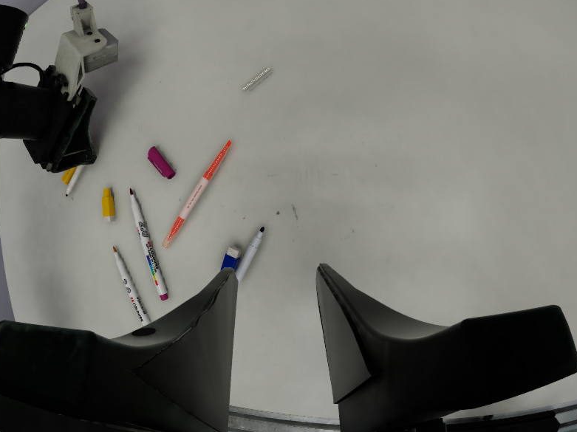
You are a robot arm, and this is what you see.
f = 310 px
Forward gap along the approach axis between gripper tips and the orange pen at pixel 201,187? Measure in centimetres. A rough figure will do. Answer in JSON. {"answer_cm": 15}
For alignment with the white pen at pixel 146,241, what lateral step should the arm take? Measure in centimetres. A rough figure will do. Answer in JSON. Count right as positive. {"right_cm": -14}
What is the fingertip distance to the surface at 377,261? Measure in centimetres. A rough figure will do. Answer in JSON. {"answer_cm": 17}
Is the separation between the surface at 186,270 and the tool tip below 10 centimetres? Answer in JSON. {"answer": false}
